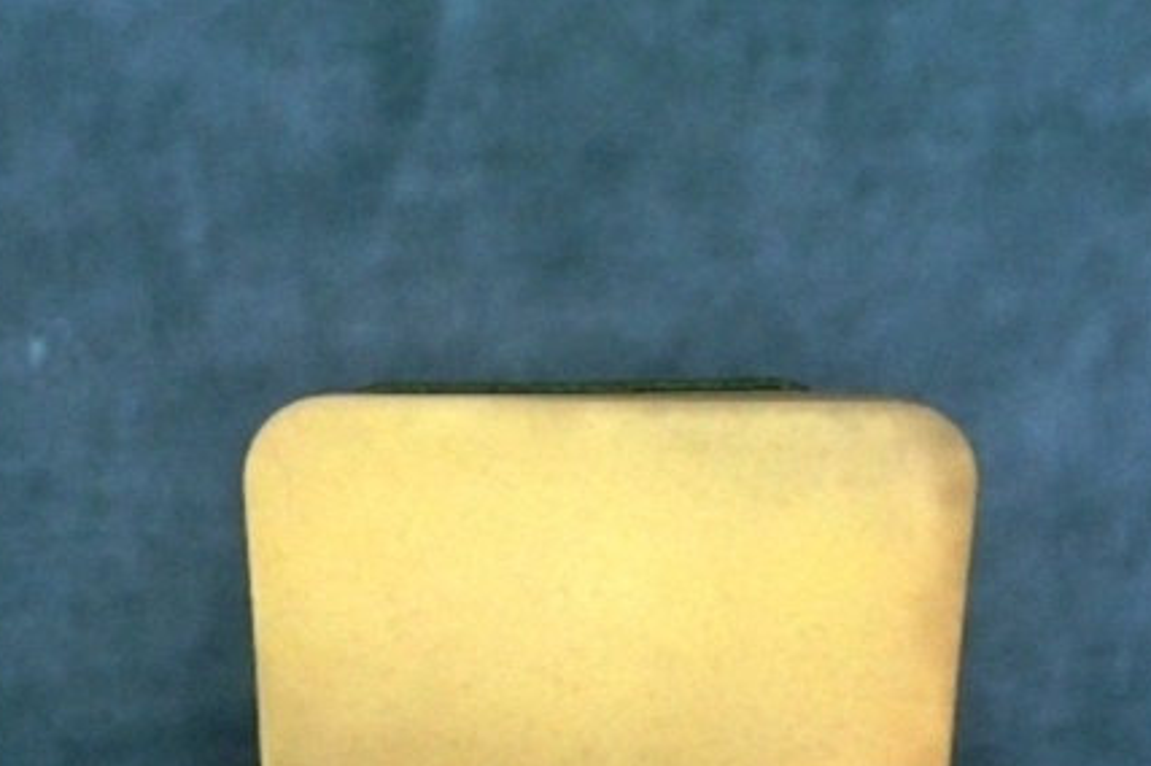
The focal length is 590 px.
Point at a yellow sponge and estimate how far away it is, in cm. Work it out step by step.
Pixel: (462, 621)
Opposite edges: (259, 726), (954, 726)
Apparent size = 954 - 259 = 695 px
True size ≈ 6.7 cm
Distance = focal length × true size / apparent size = 590 × 6.7 / 695 = 5.7 cm
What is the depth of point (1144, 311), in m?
0.082
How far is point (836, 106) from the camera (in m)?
0.081
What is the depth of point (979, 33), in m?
0.079
